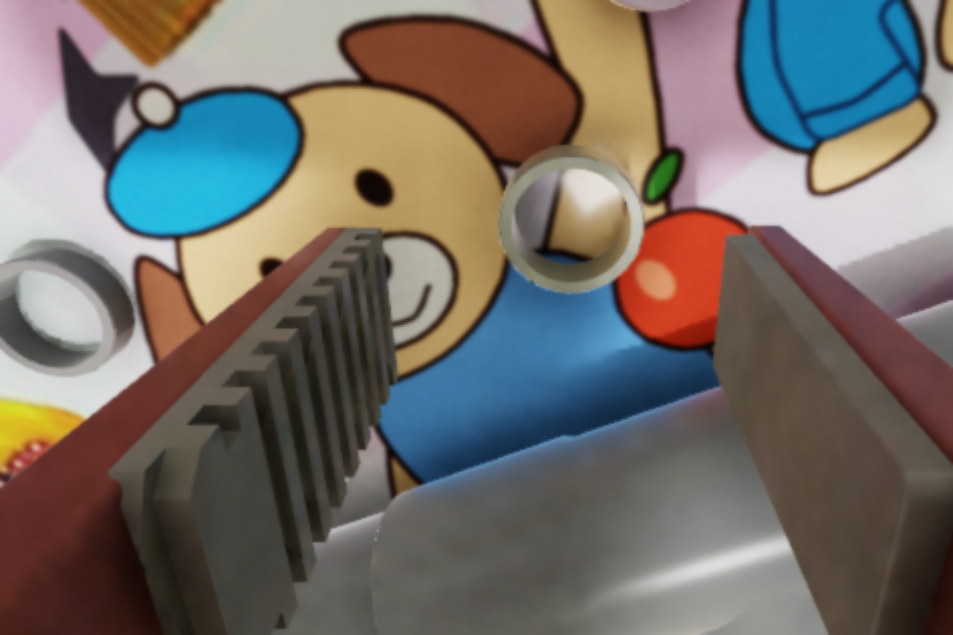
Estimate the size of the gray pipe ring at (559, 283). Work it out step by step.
Actual span ≈ 2.5 cm
Edge pixels: (571, 145), (571, 292)
Apparent span = 292 - 145 = 147 px
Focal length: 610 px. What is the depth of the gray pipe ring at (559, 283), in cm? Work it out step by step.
Depth = focal length × actual span / apparent span = 610 × 2.5 / 147 = 10.4 cm
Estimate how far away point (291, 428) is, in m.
0.048
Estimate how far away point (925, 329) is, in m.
0.097
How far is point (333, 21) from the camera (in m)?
0.098
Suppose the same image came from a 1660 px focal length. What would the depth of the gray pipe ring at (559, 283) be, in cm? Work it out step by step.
Depth = focal length × actual span / apparent span = 1660 × 2.5 / 147 = 28.2 cm
